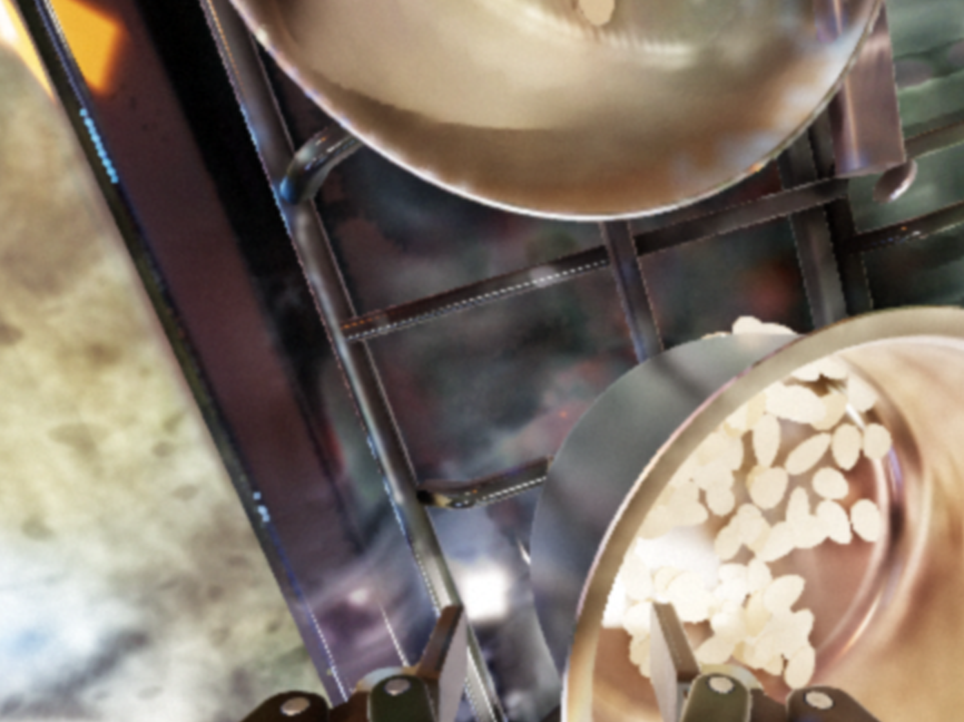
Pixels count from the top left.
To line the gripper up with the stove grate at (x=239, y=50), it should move 113mm to the left and 183mm up.
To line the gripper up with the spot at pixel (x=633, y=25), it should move 26mm to the right and 193mm up.
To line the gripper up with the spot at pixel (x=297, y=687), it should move 120mm to the left and 76mm down.
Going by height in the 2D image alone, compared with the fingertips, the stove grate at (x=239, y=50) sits higher.
